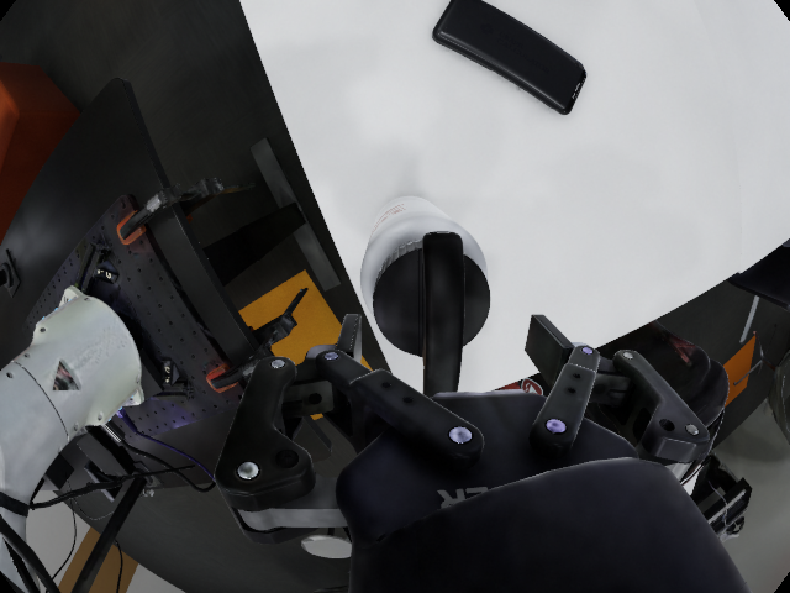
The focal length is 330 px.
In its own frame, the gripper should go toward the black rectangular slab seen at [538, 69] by 6.1 in right and 8.7 in up.
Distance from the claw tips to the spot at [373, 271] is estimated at 2.5 in.
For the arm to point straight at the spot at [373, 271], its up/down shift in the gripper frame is 0.5 in up.
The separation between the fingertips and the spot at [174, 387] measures 14.6 in.
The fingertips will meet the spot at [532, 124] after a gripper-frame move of 6.1 in right, 5.9 in up and 10.0 in forward.
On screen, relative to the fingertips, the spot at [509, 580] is lower.
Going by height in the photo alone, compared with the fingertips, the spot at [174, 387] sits lower.
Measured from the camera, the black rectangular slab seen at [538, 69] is 12.4 in away.
